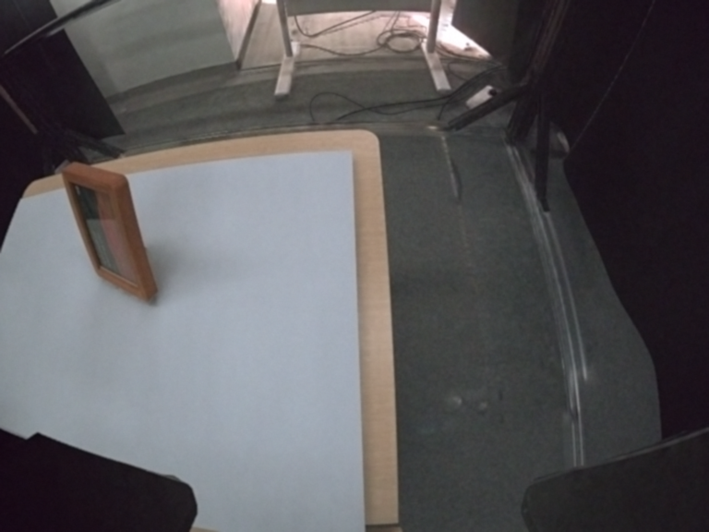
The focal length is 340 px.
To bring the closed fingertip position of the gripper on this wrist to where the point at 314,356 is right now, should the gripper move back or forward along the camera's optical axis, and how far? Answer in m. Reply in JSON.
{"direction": "forward", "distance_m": 0.300}

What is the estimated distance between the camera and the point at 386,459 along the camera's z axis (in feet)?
1.10

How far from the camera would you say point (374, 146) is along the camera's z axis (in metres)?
0.51

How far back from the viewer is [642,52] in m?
0.63

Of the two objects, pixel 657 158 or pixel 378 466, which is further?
pixel 657 158

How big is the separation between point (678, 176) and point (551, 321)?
0.60 metres

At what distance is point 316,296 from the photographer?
1.300ft

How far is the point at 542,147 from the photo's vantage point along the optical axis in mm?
1070

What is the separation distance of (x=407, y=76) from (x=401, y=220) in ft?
2.71

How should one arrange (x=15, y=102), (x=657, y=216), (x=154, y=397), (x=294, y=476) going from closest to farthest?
(x=294, y=476), (x=154, y=397), (x=657, y=216), (x=15, y=102)

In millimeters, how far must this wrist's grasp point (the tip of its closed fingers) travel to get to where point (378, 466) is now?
315

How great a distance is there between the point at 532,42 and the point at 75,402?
185.4 cm

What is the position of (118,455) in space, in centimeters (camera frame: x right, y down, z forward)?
(-29.5, 23.8, 31.1)

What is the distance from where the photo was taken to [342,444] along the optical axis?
0.33m

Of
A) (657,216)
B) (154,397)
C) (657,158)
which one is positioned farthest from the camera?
(657,216)

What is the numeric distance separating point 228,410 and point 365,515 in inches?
7.63

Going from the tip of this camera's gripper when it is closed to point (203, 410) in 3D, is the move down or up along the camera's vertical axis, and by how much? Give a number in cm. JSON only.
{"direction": "down", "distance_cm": 11.1}

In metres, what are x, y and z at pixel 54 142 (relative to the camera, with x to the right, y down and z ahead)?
(-1.380, -0.566, 1.072)

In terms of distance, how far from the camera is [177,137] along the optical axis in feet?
4.26

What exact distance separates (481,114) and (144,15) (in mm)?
1587

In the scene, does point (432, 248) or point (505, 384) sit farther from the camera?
point (432, 248)

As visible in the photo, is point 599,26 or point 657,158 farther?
point 599,26

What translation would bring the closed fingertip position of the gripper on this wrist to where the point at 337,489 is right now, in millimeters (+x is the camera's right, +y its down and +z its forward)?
(-18, 182, 240)

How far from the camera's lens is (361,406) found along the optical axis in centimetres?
36.2

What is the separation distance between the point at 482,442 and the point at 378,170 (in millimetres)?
793

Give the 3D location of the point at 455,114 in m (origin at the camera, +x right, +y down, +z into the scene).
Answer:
(0.435, -0.649, 1.334)

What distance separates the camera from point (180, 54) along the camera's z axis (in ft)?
4.39
